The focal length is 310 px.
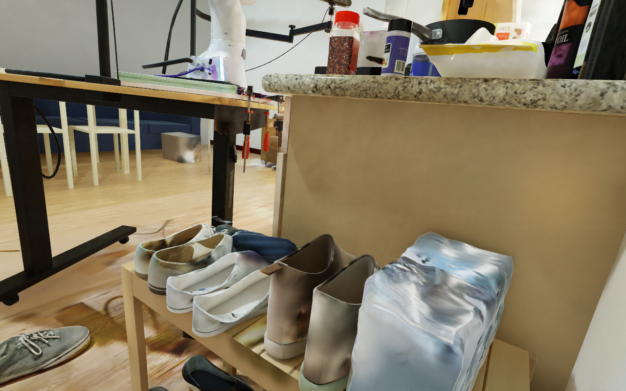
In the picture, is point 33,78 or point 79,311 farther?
point 79,311

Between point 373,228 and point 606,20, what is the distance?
0.471 meters

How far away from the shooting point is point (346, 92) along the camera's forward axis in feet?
1.775

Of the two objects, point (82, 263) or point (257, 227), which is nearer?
point (82, 263)

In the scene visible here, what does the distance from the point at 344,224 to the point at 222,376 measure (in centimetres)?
60.4

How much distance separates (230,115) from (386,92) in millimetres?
563

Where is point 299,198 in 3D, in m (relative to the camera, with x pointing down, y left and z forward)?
(0.006, 0.030, 0.698)

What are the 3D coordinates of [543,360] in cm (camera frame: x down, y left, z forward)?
(25.9, -36.2, 48.4)

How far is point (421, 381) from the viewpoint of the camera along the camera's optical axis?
10.51 inches

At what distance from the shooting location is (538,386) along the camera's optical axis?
493mm

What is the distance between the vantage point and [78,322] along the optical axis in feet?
3.509

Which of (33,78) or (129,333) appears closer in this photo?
(129,333)

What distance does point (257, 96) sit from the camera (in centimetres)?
117.5

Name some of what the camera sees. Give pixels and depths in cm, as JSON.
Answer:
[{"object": "white shoe", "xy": [218, 317], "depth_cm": 41.8}, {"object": "silvery bag", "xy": [431, 345], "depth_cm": 25.4}, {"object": "grey shoe", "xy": [54, 352], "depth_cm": 88.6}]

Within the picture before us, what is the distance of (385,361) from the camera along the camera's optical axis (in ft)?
0.949

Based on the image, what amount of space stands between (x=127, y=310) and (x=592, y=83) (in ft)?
2.750

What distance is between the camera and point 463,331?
10.60 inches

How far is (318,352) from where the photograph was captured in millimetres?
346
